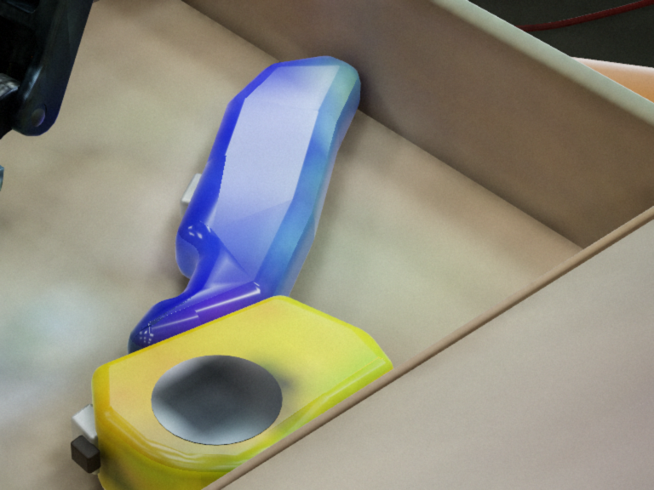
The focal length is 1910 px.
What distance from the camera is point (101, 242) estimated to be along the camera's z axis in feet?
1.758

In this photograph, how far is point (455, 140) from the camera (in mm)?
564

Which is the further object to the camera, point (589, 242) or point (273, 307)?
point (589, 242)

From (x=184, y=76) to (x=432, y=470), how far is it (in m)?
0.280

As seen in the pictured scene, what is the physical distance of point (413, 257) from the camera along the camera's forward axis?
0.535m

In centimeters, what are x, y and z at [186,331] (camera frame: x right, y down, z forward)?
(-3.4, 2.1, 46.8)

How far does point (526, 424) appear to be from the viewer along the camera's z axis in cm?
35.2

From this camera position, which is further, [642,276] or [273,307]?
[273,307]

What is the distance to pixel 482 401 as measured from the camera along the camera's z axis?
1.239 feet

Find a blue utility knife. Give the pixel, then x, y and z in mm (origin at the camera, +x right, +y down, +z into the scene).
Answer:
(284, 120), at (-12, -36, 552)

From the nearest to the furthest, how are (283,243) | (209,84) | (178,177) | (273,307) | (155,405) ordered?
(155,405)
(273,307)
(283,243)
(178,177)
(209,84)

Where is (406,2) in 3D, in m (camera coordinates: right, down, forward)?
(0.023, -0.071, 0.557)

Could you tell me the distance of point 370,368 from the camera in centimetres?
46.0

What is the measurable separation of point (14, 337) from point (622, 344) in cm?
18.9

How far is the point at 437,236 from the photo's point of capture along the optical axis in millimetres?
543

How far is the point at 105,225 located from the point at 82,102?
0.062 m

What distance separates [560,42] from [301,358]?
112.1 centimetres

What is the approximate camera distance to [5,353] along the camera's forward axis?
0.498m
